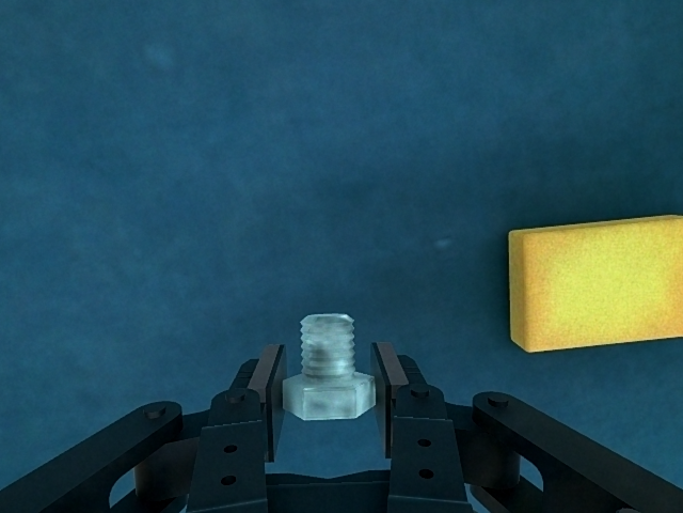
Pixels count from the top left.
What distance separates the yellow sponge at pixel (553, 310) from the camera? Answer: Approx. 23.5 centimeters.
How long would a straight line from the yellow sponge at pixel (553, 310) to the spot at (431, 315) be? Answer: Approx. 6.5 centimeters.
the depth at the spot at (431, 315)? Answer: Approx. 25.2 centimeters.
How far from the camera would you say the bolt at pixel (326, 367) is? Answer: Approx. 13.6 centimeters.
